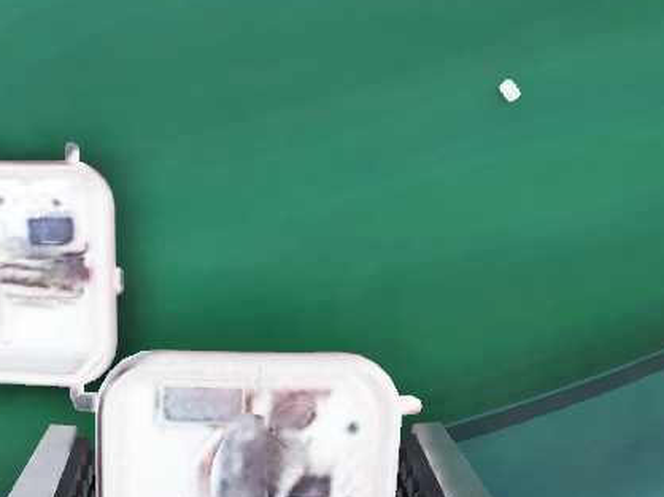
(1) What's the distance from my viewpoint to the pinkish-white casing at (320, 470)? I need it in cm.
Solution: around 10.5 cm
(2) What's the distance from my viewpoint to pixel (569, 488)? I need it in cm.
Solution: around 15.5 cm
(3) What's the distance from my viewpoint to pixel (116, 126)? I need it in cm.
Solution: around 13.5 cm
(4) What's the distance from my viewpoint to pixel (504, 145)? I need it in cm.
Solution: around 14.9 cm
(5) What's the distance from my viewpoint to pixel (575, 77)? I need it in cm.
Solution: around 15.1 cm
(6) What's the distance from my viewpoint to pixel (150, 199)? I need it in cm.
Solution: around 13.7 cm
